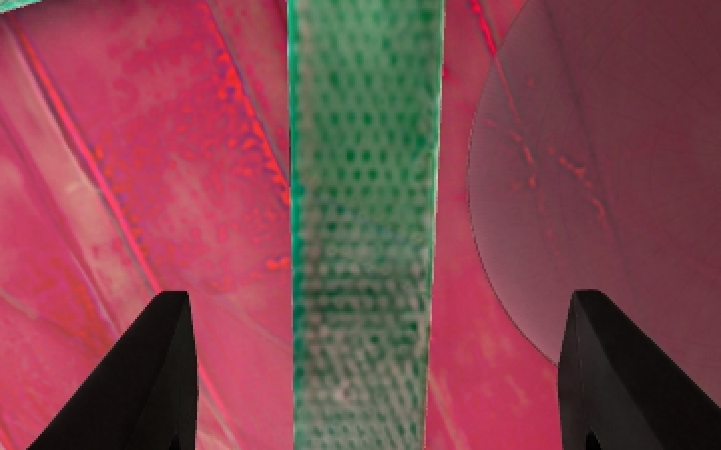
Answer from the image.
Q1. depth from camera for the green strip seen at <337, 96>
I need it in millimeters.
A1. 115 millimeters

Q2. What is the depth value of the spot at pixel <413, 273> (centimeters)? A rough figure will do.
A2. 12 centimeters

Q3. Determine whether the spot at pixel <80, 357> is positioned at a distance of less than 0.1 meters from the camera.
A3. no

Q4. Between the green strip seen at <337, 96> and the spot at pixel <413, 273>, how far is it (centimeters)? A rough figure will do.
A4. 2 centimeters

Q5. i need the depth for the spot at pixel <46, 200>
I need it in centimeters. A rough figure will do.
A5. 19 centimeters

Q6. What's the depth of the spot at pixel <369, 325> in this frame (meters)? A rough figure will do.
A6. 0.12 meters

